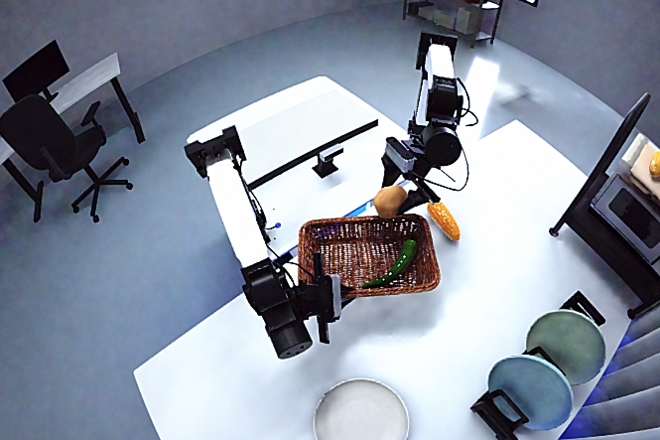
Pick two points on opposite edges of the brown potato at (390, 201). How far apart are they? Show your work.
Physical size ≈ 6.7 cm
Edges: (390, 185), (390, 218)
Size in the image = 218 − 185 = 33 px
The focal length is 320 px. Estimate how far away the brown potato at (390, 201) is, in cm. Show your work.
Depth = focal length × physical size / size in the image = 320 × 6.7 / 33 = 65.0 cm
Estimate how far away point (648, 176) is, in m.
0.540
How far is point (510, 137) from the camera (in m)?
1.090
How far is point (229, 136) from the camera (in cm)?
42.0
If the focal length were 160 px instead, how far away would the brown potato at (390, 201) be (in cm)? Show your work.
Depth = focal length × physical size / size in the image = 160 × 6.7 / 33 = 32.5 cm
